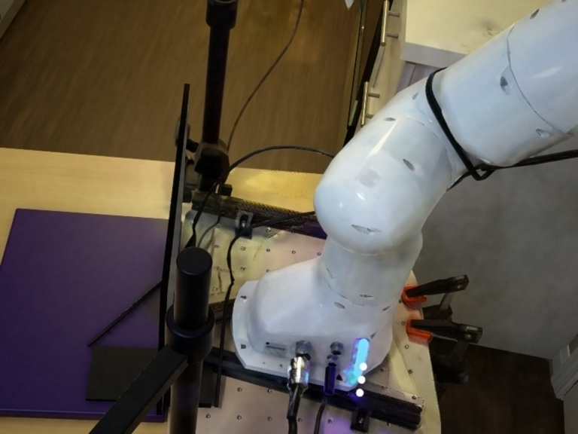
Range to the point at (333,133)?
[a] 1.9 ft
[b] 3.9 ft
[c] 8.1 ft
c
Where along the depth axis is the clamp @ (430,313), counting from the camera?
[a] 8.2 ft
[b] 3.9 ft
b
What's the length of the vector from the point at (147,208) to the clamp @ (430,313)?
[a] 3.4 ft
[b] 1.6 ft
[c] 5.0 ft
[d] 2.3 ft
b
Give me the depth of the point at (299,417).
[a] 3.2 ft
[b] 2.3 ft
a
Quick one: depth of the point at (147,208)?
[a] 1.0 ft
[b] 3.9 ft
[c] 0.5 ft
[d] 2.0 ft
b
Tell me the distance between the point at (251,171) and the point at (232,346).
[a] 1.2 ft
[b] 0.6 ft
a
How far does the point at (233,38) lie from the point of view of this shot?
[a] 8.9 ft
[b] 5.8 ft
[c] 3.8 ft
[d] 13.5 ft
a
quick q: the point at (360,78) under 8 ft from the cam?
[a] Yes
[b] No
a
